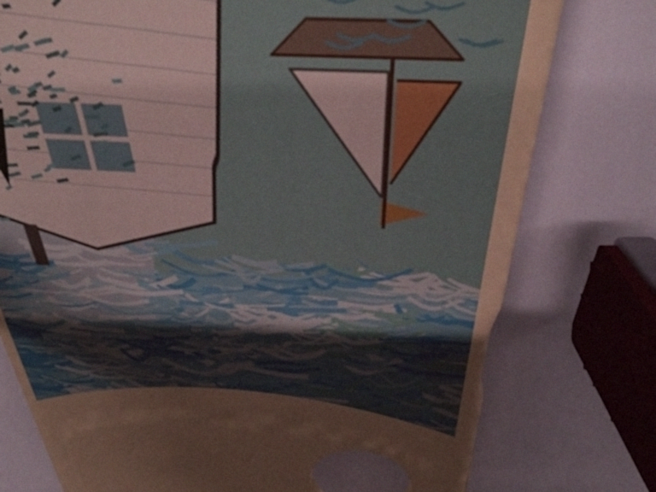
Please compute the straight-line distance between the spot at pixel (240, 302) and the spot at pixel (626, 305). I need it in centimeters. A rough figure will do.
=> about 5 cm
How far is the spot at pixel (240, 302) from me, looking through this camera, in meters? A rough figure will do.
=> about 0.09 m
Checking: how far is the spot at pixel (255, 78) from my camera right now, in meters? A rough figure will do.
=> about 0.07 m
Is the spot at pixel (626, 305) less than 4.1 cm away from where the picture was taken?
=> no
